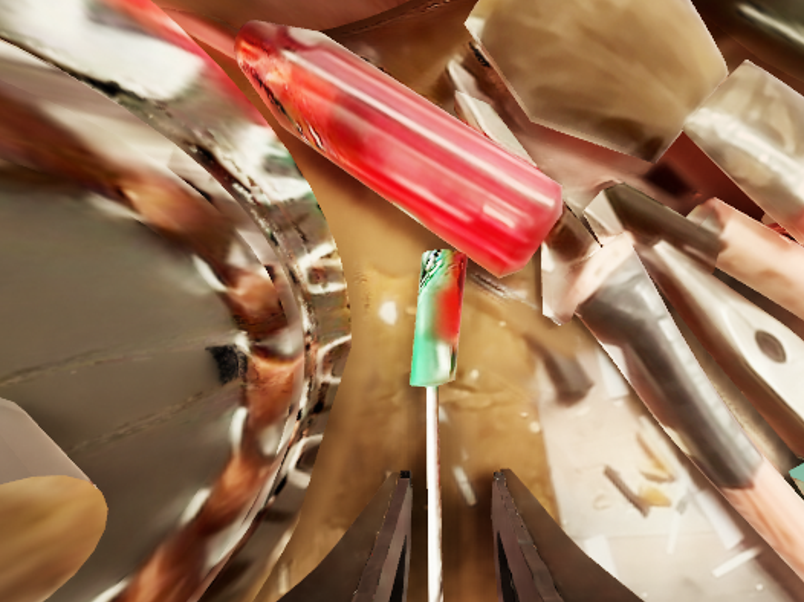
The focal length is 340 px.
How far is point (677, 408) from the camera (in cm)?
9.0
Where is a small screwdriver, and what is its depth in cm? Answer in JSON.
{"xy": [428, 356], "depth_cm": 8.3}
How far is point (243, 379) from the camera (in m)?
0.073
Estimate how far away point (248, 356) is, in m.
0.072
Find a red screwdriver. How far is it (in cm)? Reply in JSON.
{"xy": [480, 210], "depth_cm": 8.2}
